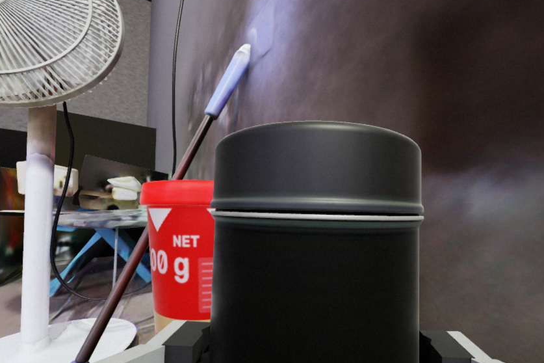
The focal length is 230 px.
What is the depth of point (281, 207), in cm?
5.8
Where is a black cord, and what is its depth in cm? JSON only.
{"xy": [73, 292], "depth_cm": 48.6}
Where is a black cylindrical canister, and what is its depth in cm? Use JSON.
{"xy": [319, 176], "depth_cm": 5.8}
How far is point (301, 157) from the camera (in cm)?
5.9
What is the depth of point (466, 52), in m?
0.146
